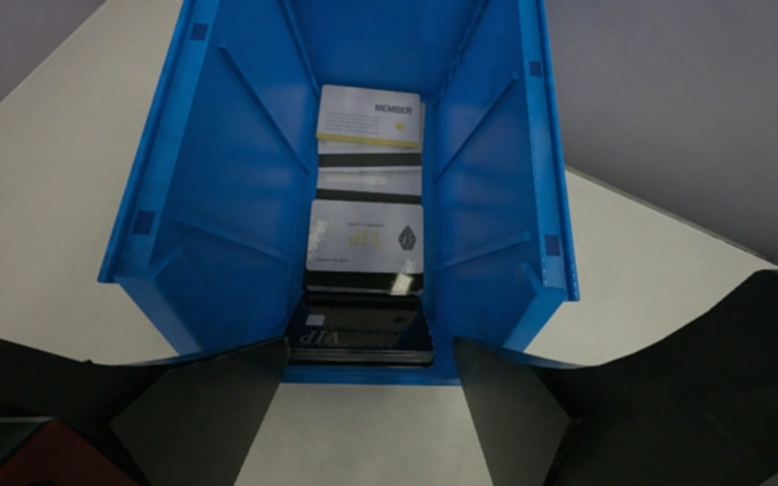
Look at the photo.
I need to move sideways to line up with the card at x=388, y=248, and the move is 1.0 cm right.
Measured from the fingertips in the gripper frame, the spot at pixel x=121, y=128 lies 21.1 cm left, 8.5 cm up and 13.7 cm forward.
The three-part move needed to put the fingertips on the spot at pixel x=776, y=96 is 25.5 cm right, 10.6 cm up and 9.4 cm forward.
For the fingertips to be even with the black card at x=345, y=310, the arm must advance 3.5 cm.
The off-center distance of the black card at x=345, y=310 from the gripper centerline is 1.8 cm left.
